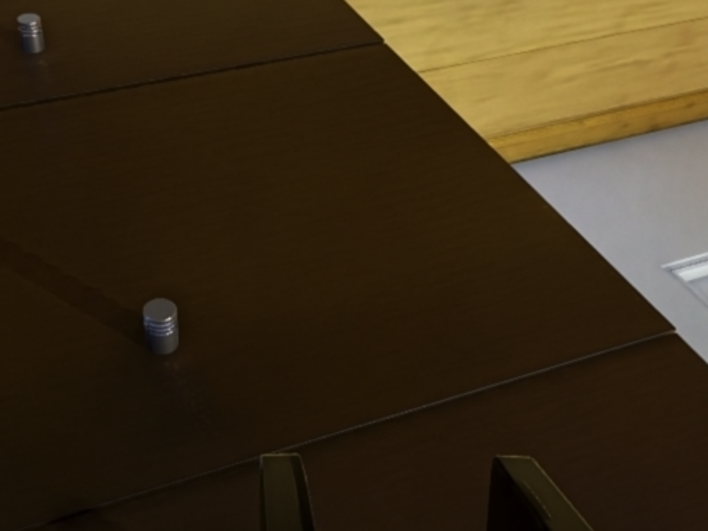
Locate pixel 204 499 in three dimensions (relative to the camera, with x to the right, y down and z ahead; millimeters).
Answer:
(-45, 70, 264)

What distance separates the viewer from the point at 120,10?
0.494 m

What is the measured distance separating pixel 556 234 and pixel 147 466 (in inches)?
7.58

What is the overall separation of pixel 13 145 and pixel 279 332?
163mm

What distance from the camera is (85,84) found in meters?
0.433

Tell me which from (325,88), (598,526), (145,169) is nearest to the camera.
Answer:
(598,526)

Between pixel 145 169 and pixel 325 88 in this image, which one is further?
pixel 325 88

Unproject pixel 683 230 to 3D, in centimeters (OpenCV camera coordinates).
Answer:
(37.5, -3.8, 109.1)

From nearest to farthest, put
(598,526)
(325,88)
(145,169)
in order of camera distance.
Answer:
(598,526)
(145,169)
(325,88)

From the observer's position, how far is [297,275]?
342mm

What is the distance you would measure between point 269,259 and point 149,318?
66mm

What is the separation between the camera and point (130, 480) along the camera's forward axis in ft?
0.869

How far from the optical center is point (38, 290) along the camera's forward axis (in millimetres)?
323

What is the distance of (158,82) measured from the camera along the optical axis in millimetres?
444

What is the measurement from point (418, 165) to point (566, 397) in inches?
5.36

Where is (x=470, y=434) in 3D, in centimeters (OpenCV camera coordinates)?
(3.7, 5.4, 29.4)

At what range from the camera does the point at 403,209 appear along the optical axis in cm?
37.9

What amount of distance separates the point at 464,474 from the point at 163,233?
6.00 inches

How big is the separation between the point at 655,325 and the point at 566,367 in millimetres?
42

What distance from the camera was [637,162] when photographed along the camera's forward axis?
1.191 meters

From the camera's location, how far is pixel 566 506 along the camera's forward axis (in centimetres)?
14.4
